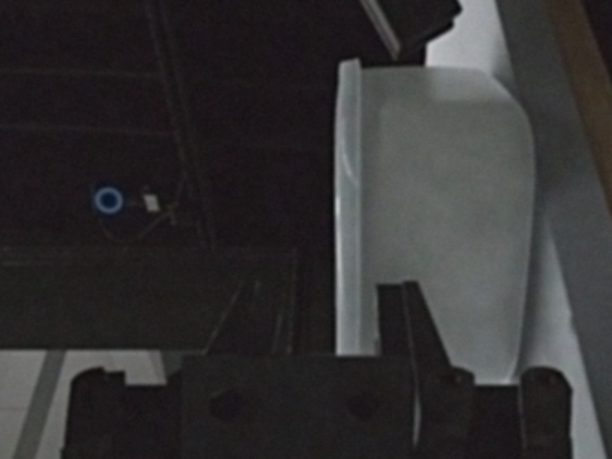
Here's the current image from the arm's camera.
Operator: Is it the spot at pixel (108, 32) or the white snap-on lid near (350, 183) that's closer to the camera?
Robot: white snap-on lid near (350, 183)
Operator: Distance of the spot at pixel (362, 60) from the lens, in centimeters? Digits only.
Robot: 147.0
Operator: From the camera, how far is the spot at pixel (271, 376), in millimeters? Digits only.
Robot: 90
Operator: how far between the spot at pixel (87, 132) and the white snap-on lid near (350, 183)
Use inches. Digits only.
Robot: 58.5
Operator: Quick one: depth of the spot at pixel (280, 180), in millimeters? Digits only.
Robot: 1674
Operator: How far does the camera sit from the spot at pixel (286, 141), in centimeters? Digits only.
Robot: 158.5
